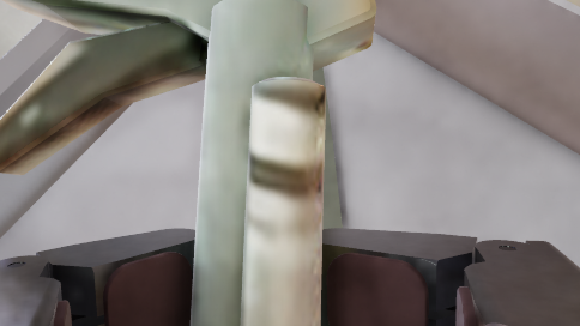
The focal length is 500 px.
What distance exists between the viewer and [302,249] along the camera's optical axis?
143 millimetres

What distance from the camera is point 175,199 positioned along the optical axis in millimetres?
420

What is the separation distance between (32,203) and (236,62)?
37.2cm

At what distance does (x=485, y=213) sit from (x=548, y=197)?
0.046m

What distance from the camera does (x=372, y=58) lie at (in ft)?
1.454

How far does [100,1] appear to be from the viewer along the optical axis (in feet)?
0.582

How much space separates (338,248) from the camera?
0.161 m

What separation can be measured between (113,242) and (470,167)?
1.004ft

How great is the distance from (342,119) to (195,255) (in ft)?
0.929

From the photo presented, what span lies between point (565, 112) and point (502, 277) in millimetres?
281

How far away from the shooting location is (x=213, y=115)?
0.160 m

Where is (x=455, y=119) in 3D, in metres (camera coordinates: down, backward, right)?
(-0.035, -0.414, 0.133)

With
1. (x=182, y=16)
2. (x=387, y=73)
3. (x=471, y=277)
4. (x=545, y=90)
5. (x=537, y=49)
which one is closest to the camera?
(x=471, y=277)

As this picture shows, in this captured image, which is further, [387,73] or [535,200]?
[387,73]

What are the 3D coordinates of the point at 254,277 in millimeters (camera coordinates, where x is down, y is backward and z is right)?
(33, -143, -10)

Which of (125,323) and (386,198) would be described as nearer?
(125,323)

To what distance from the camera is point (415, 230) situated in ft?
1.271

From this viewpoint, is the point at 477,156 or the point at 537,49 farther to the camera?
the point at 477,156

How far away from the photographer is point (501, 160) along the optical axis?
39.8 cm

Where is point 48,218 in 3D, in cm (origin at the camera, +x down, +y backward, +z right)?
(4.9, -42.8, -21.2)

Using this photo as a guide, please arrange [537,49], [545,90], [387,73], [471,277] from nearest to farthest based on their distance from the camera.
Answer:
1. [471,277]
2. [537,49]
3. [545,90]
4. [387,73]

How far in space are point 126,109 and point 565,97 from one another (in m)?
0.363

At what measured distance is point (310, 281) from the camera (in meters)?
0.144
